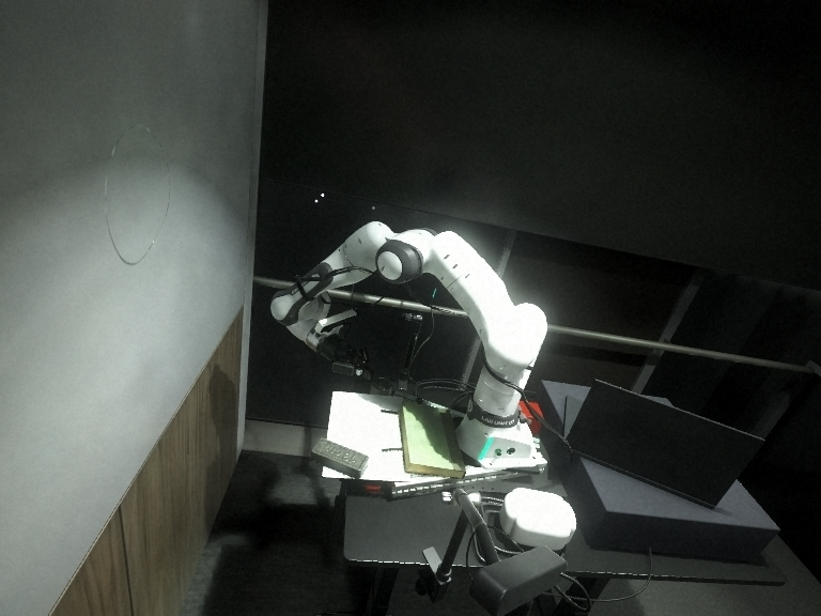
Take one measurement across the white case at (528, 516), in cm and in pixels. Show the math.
Real size ≈ 16.1 cm
Edges: (500, 511), (576, 526)
Size in the image = √((576 - 500)² + (526 - 511)²) = 77 px
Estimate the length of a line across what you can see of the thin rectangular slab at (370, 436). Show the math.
Real size ≈ 18.5 cm
Edges: (327, 434), (400, 438)
Size in the image = √((400 - 327)² + (438 - 434)²) = 73 px
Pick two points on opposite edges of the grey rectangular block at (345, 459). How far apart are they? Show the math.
Real size ≈ 13.0 cm
Edges: (313, 447), (365, 468)
Size in the image = √((365 - 313)² + (468 - 447)²) = 56 px
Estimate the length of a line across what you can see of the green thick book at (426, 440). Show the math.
Real size ≈ 14.7 cm
Edges: (401, 443), (456, 437)
Size in the image = √((456 - 401)² + (443 - 437)²) = 55 px
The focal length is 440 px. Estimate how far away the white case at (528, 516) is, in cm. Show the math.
Depth = focal length × real size / size in the image = 440 × 16.1 / 77 = 92.0 cm
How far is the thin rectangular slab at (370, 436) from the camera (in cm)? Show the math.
Depth = focal length × real size / size in the image = 440 × 18.5 / 73 = 111.5 cm
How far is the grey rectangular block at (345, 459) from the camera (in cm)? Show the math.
Depth = focal length × real size / size in the image = 440 × 13.0 / 56 = 102.1 cm
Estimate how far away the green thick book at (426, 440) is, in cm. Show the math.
Depth = focal length × real size / size in the image = 440 × 14.7 / 55 = 117.6 cm
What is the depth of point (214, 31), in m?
0.997
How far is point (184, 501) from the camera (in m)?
1.365
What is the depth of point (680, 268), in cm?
209.7
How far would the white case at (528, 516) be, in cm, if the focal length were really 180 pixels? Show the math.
Depth = focal length × real size / size in the image = 180 × 16.1 / 77 = 37.6 cm
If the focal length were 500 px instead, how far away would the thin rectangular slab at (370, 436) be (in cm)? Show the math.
Depth = focal length × real size / size in the image = 500 × 18.5 / 73 = 126.7 cm
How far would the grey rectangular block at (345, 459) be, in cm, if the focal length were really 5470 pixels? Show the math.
Depth = focal length × real size / size in the image = 5470 × 13.0 / 56 = 1269.8 cm
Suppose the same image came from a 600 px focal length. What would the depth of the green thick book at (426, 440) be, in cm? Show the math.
Depth = focal length × real size / size in the image = 600 × 14.7 / 55 = 160.4 cm
